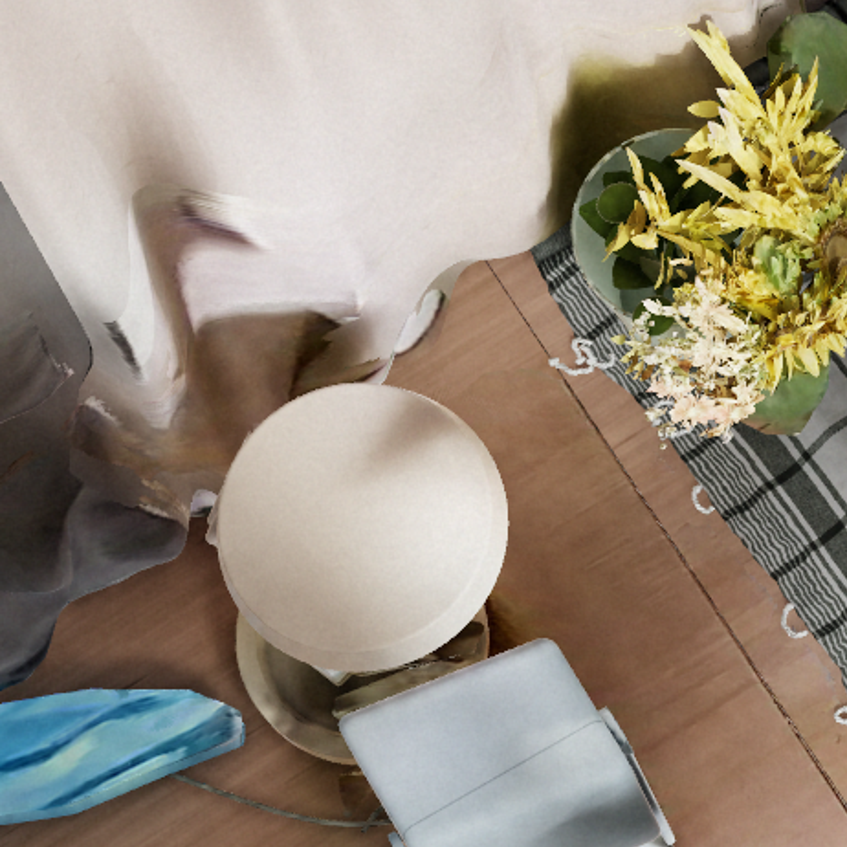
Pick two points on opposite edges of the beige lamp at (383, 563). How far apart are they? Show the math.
Physical span ≈ 19.0 cm
Opposite edges: (234, 602), (507, 532)
Apparent span = √((507 − 234)² + (602 − 532)²) = 282 px
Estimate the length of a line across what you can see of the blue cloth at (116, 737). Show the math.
Physical span ≈ 7.4 cm
Opposite edges: (108, 689), (125, 791)
Apparent span = √((125 − 108)² + (791 − 689)²) = 103 px
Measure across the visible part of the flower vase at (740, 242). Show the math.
Physical span ≈ 29.6 cm
Opposite edges: (717, 27), (761, 432)
Apparent span = √((761 − 717)² + (432 − 27)²) = 407 px
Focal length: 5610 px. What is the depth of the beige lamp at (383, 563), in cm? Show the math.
Depth = focal length × physical span / apparent span = 5610 × 19.0 / 282 = 378.0 cm
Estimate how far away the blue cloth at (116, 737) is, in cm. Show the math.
Depth = focal length × physical span / apparent span = 5610 × 7.4 / 103 = 403.0 cm
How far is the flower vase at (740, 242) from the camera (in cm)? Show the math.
Depth = focal length × physical span / apparent span = 5610 × 29.6 / 407 = 408.0 cm
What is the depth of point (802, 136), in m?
3.90
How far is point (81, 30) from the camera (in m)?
3.40
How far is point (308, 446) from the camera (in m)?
3.80
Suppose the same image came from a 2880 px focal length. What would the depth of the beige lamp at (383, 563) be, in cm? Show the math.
Depth = focal length × physical span / apparent span = 2880 × 19.0 / 282 = 194.0 cm
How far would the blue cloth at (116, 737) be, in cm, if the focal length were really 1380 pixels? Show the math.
Depth = focal length × physical span / apparent span = 1380 × 7.4 / 103 = 99.1 cm
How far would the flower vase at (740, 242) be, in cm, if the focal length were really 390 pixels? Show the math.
Depth = focal length × physical span / apparent span = 390 × 29.6 / 407 = 28.4 cm
